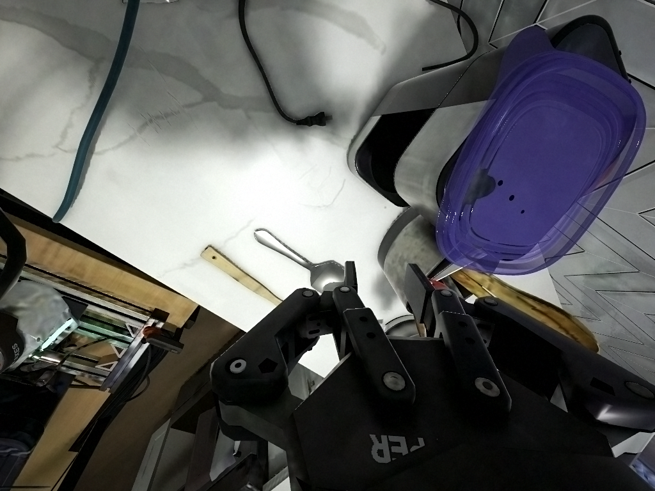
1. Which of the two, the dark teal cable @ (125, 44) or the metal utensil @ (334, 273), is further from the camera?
The metal utensil, it's more distant.
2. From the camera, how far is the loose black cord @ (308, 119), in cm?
About 36.0 cm.
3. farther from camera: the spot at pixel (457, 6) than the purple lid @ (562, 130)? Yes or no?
Yes
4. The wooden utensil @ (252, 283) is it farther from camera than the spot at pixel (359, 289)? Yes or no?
No
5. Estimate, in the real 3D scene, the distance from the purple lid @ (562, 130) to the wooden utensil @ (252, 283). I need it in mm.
It's about 456 mm.
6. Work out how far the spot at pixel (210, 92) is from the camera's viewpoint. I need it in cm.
Approximately 33.2 cm.
